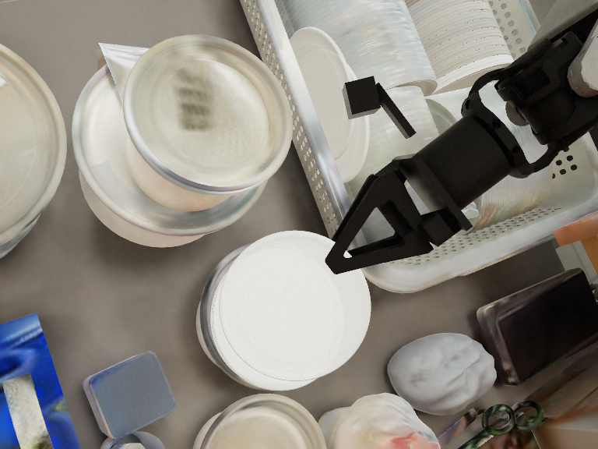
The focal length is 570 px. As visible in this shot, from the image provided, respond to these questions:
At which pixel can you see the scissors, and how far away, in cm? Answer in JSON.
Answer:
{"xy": [451, 434], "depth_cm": 62.5}

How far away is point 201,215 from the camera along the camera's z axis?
42.0 cm

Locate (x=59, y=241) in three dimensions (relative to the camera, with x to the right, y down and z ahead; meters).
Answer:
(-0.218, 0.015, 0.518)

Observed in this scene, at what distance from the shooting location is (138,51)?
0.428 meters

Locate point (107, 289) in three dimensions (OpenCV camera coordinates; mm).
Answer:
(-176, 60, 524)

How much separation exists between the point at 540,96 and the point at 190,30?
384 millimetres

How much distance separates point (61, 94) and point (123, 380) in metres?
0.287

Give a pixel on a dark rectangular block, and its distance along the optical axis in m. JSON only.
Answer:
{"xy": [557, 323], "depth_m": 0.685}

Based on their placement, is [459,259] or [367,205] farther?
[459,259]

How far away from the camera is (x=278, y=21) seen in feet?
1.745

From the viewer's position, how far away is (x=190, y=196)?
0.367 metres

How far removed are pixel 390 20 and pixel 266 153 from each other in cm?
27.6

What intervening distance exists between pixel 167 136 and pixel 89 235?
22.9cm

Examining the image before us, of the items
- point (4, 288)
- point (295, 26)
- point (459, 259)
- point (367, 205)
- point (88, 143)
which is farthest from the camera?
point (295, 26)

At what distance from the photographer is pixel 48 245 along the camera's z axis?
1.686 feet

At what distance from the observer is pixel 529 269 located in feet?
2.417

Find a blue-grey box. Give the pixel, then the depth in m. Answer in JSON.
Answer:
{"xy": [115, 394], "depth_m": 0.435}

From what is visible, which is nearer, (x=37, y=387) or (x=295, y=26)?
(x=37, y=387)

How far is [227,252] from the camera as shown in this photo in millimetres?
580

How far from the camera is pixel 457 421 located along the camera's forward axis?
0.633 m
